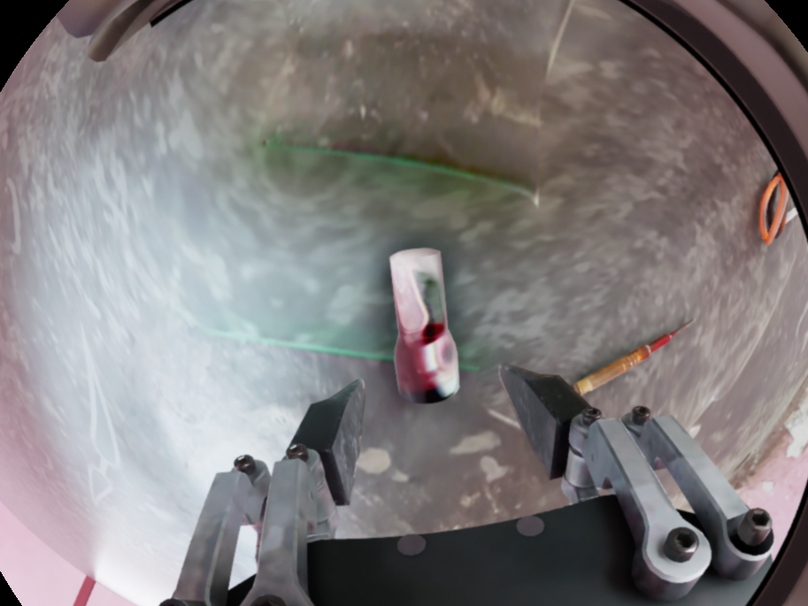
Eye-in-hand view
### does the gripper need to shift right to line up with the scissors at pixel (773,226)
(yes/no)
yes

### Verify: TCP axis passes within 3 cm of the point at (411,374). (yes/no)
yes

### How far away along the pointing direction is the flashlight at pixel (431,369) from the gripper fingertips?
around 2.8 cm

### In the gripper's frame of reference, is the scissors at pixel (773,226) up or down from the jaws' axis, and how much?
up by 9.8 cm

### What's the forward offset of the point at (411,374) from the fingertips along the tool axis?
around 3.0 cm

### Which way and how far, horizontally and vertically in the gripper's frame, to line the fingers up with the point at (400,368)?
left by 1.4 cm / down by 1.0 cm

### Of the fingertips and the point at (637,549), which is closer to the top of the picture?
the fingertips

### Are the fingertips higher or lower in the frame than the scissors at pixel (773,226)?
lower

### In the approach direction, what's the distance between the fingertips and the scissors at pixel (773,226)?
around 2.2 cm

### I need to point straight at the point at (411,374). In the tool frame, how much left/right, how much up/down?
left by 0.8 cm / down by 1.2 cm

